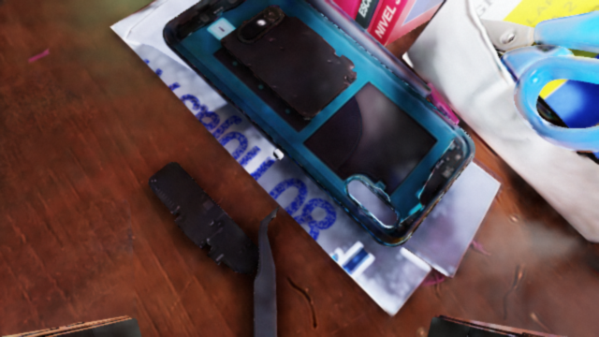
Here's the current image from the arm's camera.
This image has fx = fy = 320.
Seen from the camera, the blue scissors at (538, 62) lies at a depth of 11.3 cm.
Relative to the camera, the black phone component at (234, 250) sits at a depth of 14.3 cm.
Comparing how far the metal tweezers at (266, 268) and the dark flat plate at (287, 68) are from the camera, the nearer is the metal tweezers.
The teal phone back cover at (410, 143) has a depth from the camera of 16.9 cm.
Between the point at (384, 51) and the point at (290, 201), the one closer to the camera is the point at (290, 201).
